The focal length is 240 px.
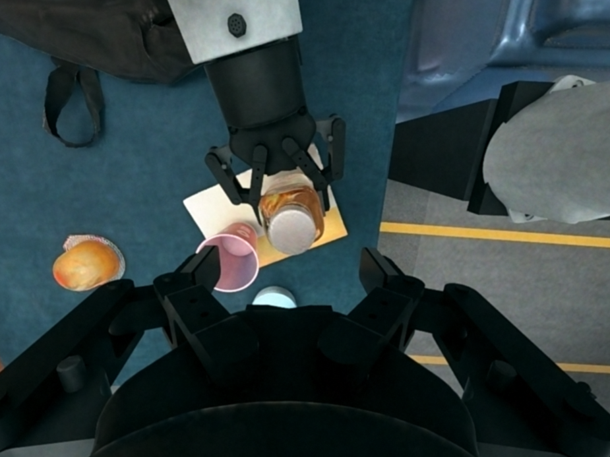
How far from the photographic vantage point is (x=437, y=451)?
0.084 ft

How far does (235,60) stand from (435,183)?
0.41 m

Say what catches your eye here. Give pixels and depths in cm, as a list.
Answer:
- orange jelly cup (100,258): 35.7 cm

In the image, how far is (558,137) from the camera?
0.908 feet

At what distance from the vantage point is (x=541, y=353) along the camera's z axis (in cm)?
6.9

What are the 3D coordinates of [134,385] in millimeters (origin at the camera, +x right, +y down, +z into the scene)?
(-40, 37, 54)

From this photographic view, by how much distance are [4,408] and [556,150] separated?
41.5cm

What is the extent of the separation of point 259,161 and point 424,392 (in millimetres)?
213

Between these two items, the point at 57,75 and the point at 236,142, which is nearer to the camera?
the point at 236,142

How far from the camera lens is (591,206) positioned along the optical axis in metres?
0.27

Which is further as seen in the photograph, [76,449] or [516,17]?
[516,17]

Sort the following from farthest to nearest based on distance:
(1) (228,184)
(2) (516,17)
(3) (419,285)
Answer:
(2) (516,17) → (1) (228,184) → (3) (419,285)

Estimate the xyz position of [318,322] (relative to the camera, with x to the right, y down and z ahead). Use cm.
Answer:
(0.4, 3.0, 7.8)

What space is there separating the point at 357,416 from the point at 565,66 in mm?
599

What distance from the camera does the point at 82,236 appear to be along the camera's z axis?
0.37 meters

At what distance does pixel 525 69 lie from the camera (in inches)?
16.10

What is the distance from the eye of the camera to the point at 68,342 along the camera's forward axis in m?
0.06

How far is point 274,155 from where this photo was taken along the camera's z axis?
0.24 meters
